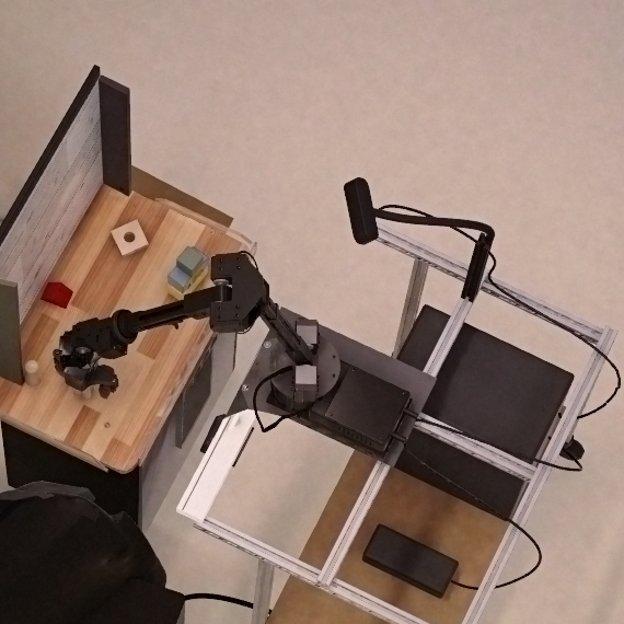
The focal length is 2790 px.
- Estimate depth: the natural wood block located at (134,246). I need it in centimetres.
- Its depth is about 410 cm.
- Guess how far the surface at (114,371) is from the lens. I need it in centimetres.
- 394 cm from the camera.
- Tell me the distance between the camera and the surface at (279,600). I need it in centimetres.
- The camera is 431 cm from the surface at (279,600).
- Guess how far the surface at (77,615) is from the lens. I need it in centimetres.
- Somewhere near 395 cm.
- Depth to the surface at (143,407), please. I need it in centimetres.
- 403 cm from the camera.
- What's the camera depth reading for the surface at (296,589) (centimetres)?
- Roughly 432 cm.
